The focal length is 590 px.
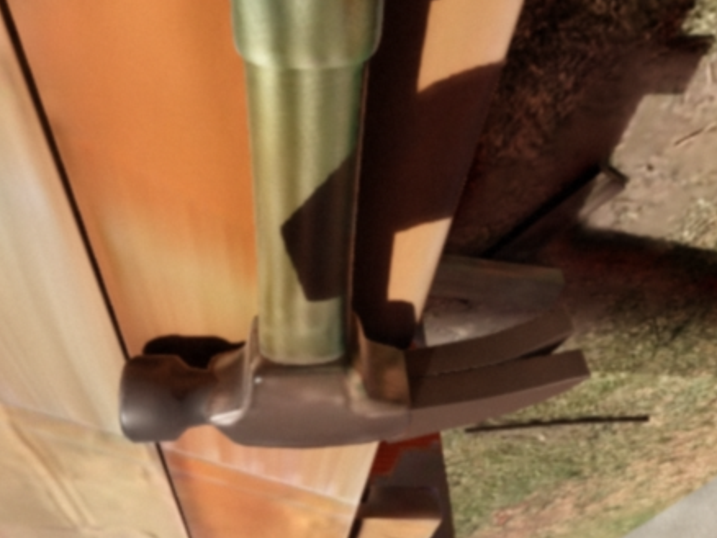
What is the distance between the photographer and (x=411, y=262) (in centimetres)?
17.0

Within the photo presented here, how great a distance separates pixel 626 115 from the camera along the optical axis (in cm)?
97.0

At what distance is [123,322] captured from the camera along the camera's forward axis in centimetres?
18.2

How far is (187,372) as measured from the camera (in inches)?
7.31

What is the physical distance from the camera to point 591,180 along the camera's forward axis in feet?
3.379

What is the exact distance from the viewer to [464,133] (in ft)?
0.455

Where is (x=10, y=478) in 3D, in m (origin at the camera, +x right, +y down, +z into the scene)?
(-0.171, 0.103, 0.267)

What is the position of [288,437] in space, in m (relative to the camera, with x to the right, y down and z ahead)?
(-0.024, 0.056, 0.189)

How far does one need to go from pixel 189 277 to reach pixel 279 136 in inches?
2.91

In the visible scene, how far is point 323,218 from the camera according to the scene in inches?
4.90

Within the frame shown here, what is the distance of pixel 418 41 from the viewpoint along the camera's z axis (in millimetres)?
122

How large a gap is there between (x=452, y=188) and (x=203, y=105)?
2.46 inches

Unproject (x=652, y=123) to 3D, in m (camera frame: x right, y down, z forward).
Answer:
(0.443, -0.217, 0.987)

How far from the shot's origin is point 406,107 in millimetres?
132
